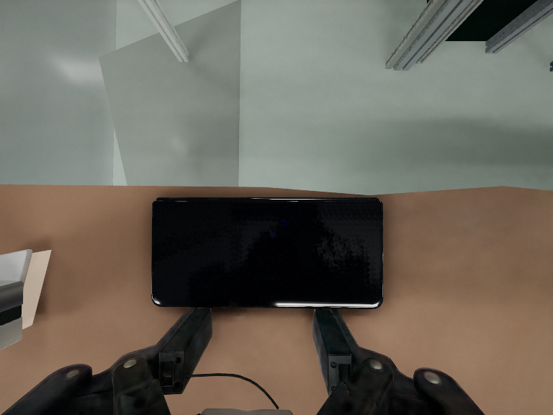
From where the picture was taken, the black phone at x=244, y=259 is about one hundred forty-five millimetres away.
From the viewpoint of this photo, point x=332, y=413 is sixty-four millimetres away.
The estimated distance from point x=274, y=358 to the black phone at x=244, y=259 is seventy-eight millimetres.
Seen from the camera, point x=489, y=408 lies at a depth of one hundred fifty-three millimetres.
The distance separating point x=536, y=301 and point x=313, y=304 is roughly one hundred sixty millimetres.
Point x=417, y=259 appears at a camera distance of one hundred fifty-five millimetres.
